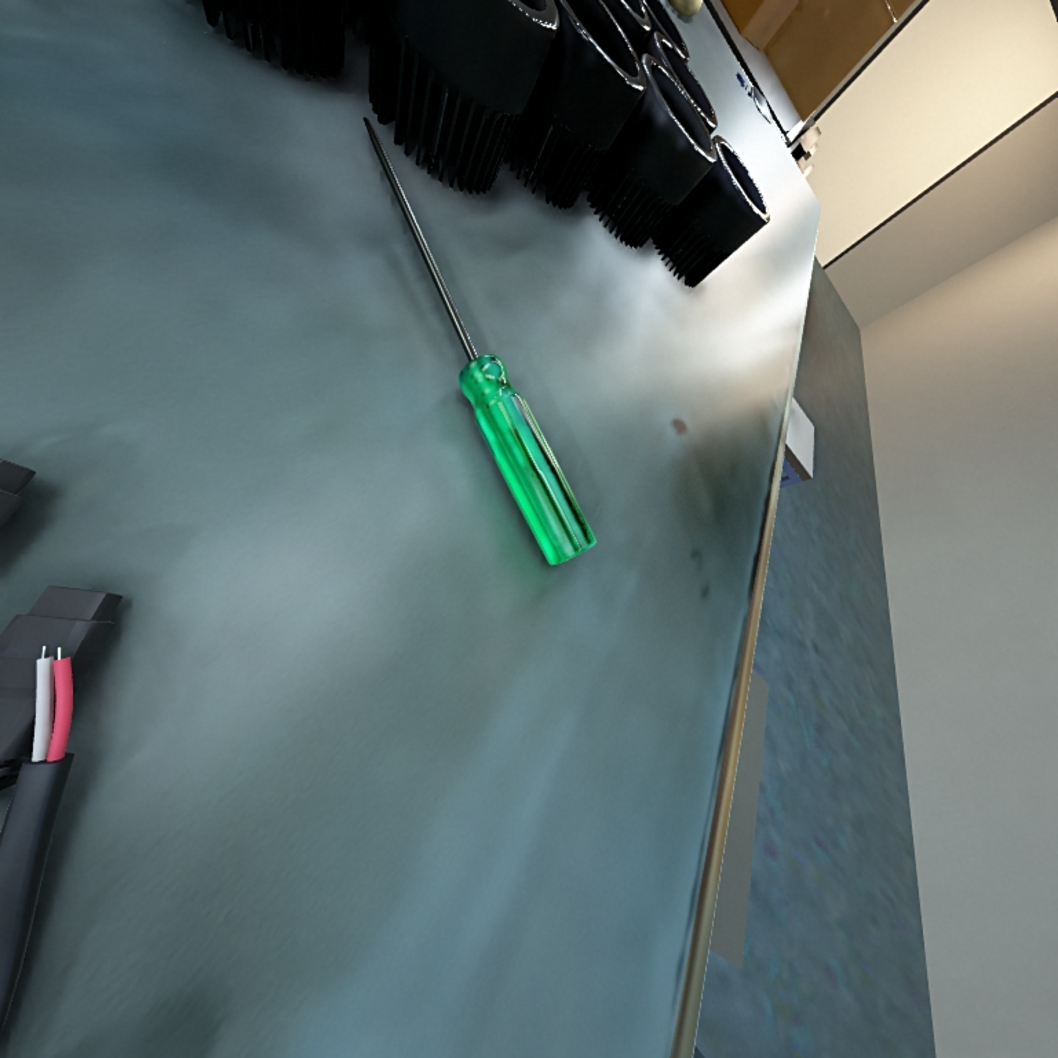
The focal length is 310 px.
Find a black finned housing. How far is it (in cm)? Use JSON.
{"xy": [449, 77], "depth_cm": 10.4}
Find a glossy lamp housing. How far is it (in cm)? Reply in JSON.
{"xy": [697, 94], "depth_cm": 20.4}
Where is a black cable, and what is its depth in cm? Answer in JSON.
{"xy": [48, 761], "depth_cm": 4.5}
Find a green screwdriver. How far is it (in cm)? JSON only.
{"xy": [532, 485], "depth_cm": 9.5}
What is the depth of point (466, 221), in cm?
13.2
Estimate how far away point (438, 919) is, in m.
0.068
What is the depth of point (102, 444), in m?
0.062
